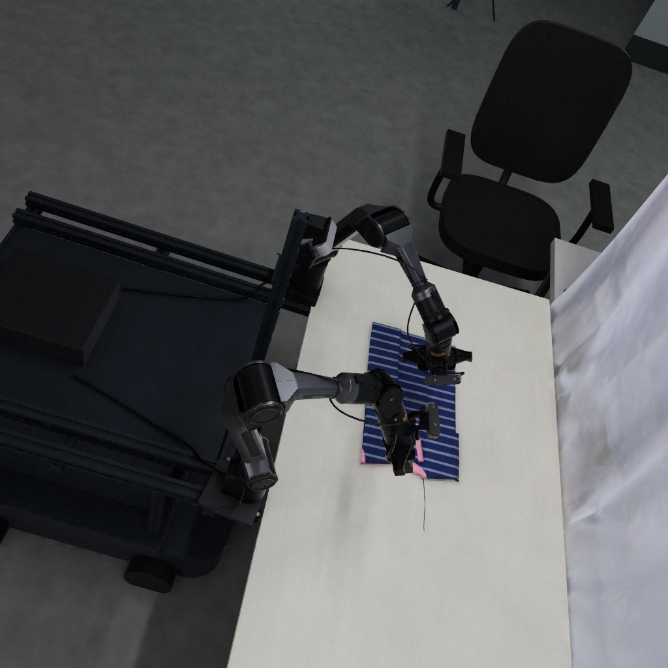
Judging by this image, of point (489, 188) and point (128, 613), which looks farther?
point (489, 188)

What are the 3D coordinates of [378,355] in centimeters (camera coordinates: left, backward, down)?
(-11.4, -186.8, 5.7)

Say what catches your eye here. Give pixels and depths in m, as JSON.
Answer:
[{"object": "thin dark rod", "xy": [124, 406], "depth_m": 1.639}]

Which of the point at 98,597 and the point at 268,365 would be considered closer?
the point at 268,365

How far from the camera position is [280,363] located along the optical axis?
8.845 feet

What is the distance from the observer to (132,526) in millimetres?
1953

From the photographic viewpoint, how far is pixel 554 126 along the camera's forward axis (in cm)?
270.2

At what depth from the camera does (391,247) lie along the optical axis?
61.46 inches

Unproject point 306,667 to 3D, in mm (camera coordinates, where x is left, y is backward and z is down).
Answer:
(53, -1370, 632)

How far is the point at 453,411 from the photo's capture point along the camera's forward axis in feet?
5.992

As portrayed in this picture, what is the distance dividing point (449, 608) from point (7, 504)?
117.6 centimetres

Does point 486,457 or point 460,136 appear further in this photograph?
point 460,136

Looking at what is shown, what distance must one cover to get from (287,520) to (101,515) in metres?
0.674

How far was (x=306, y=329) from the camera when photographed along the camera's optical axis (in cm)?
187.3

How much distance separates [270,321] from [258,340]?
0.075m

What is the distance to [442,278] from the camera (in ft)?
6.959

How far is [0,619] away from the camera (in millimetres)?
1942

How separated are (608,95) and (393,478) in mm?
1737
